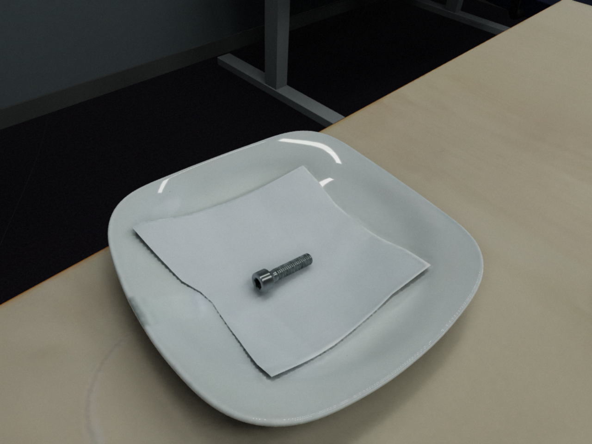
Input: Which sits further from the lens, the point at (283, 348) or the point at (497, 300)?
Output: The point at (497, 300).
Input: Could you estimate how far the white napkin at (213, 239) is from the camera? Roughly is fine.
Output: About 8 in from the camera.
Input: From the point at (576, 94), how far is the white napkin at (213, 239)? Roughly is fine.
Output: 13 in or so.
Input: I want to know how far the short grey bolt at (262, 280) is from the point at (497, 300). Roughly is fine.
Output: Around 5 in.
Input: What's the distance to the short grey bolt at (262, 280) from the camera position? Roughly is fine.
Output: Maybe 7 in.
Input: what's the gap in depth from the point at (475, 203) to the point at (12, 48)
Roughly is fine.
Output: I'd say 45 in.
